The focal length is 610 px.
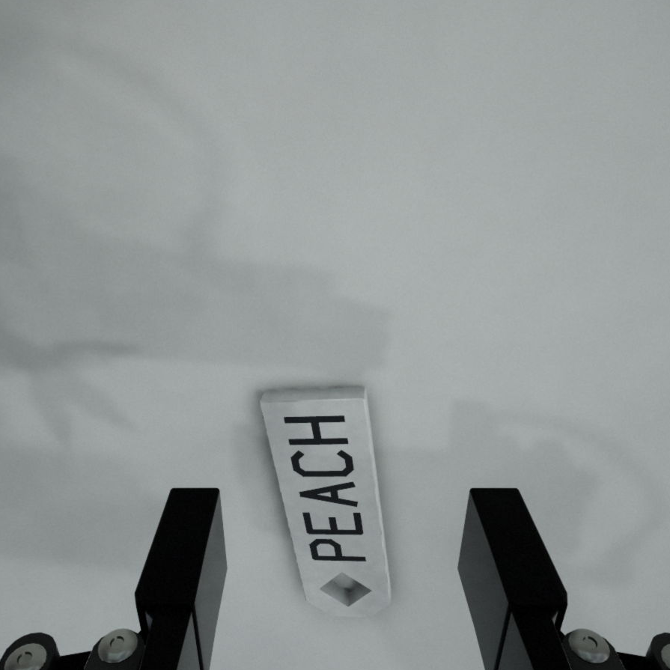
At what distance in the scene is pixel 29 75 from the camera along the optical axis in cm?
12.1

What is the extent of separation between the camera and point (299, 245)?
133mm

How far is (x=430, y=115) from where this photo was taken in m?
0.116

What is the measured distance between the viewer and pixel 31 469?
7.07 inches

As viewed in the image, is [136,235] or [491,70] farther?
[136,235]

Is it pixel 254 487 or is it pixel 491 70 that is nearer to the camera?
pixel 491 70

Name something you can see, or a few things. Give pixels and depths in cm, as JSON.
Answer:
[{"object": "name tag", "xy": [341, 510], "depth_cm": 16.5}]

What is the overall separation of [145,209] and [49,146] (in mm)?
23

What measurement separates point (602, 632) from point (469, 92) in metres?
0.162

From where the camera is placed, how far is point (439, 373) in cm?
14.5

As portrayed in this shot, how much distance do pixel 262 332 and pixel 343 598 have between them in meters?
0.093

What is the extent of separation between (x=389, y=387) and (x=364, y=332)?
1.6 centimetres

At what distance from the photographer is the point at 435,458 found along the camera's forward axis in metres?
0.159

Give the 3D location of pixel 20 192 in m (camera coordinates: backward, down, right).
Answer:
(-0.134, -0.031, -0.070)

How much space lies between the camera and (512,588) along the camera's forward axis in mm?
78

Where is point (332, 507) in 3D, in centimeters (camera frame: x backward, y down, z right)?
(-16.5, 4.6, -0.1)

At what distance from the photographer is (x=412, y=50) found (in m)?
0.111

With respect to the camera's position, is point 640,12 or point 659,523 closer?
point 640,12
